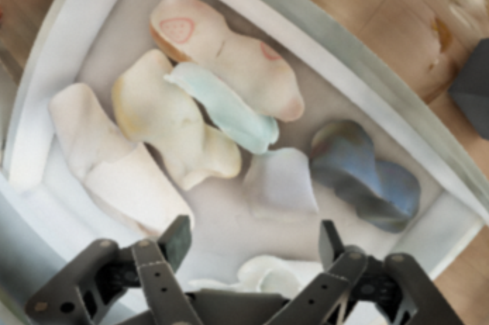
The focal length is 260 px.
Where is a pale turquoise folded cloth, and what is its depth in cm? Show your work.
Position in the image: (243, 131)
Edge pixels: (173, 71), (273, 143)
Size in the image = √((273 - 173)² + (143 - 71)²) = 123 px
Actual size ≈ 9.2 cm
Depth = focal length · actual size / size in the image = 260 · 9.2 / 123 = 19.4 cm
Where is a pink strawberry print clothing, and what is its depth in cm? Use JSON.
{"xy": [192, 40], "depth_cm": 19.4}
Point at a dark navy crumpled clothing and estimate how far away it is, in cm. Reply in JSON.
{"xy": [344, 144], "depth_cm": 21.0}
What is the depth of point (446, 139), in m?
0.141
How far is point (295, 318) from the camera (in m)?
0.062
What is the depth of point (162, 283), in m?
0.072
